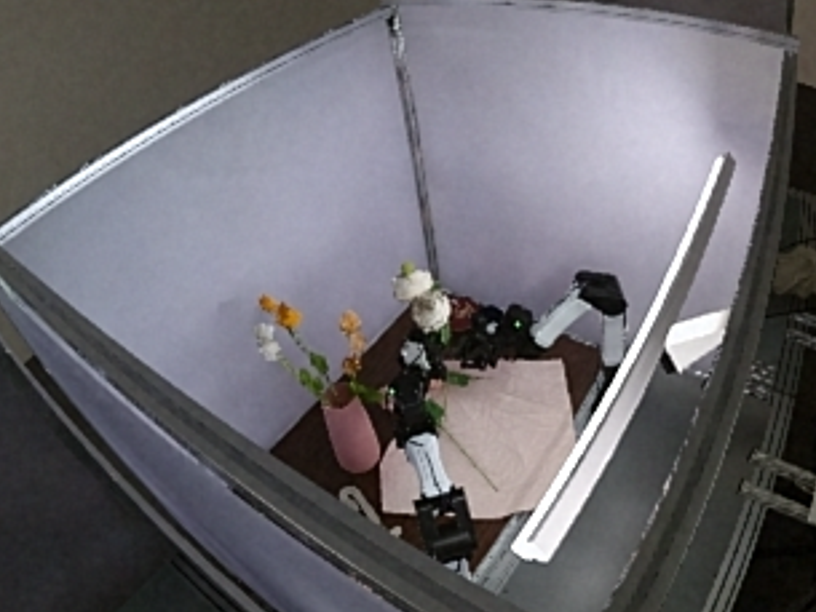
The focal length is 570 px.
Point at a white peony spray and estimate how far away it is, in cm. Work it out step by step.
Pixel: (410, 287)
Endpoints: (401, 272), (449, 334)
Apparent size = √((449 - 401)² + (334 - 272)²) = 78 px
Actual size ≈ 17.6 cm
Depth = focal length × actual size / apparent size = 570 × 17.6 / 78 = 128.6 cm
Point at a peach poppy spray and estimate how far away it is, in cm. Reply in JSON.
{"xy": [357, 340], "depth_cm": 129.5}
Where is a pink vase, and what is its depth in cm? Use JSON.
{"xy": [354, 450], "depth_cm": 145.4}
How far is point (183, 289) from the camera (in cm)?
126.0
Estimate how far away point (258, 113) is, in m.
1.252
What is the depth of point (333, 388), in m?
1.417
